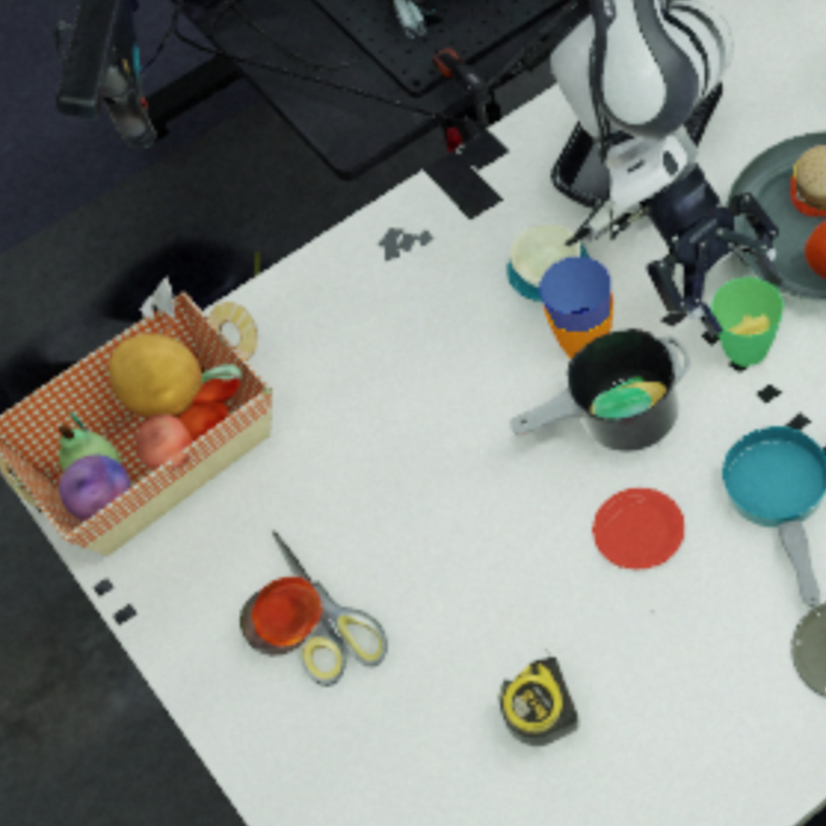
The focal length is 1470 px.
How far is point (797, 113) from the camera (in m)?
1.822
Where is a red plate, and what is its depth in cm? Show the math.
Location: (620, 540)
Endpoints: (592, 529), (683, 529)
Apparent size = 683 - 592 = 91 px
Physical size: about 9.6 cm
Depth = focal length * physical size / apparent size = 1470 * 9.6 / 91 = 155.1 cm
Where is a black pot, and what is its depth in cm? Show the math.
Location: (640, 356)
Endpoints: (592, 437), (610, 331)
Apparent size = sqrt((610 - 592)^2 + (437 - 331)^2) = 108 px
Physical size: about 11.8 cm
Depth = focal length * physical size / apparent size = 1470 * 11.8 / 108 = 160.6 cm
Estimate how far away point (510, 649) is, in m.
1.510
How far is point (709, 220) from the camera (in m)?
1.561
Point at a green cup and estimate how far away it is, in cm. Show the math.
Location: (762, 300)
Endpoints: (739, 278), (762, 360)
Apparent size = sqrt((762 - 739)^2 + (360 - 278)^2) = 85 px
Physical size: about 9.4 cm
Depth = focal length * physical size / apparent size = 1470 * 9.4 / 85 = 162.6 cm
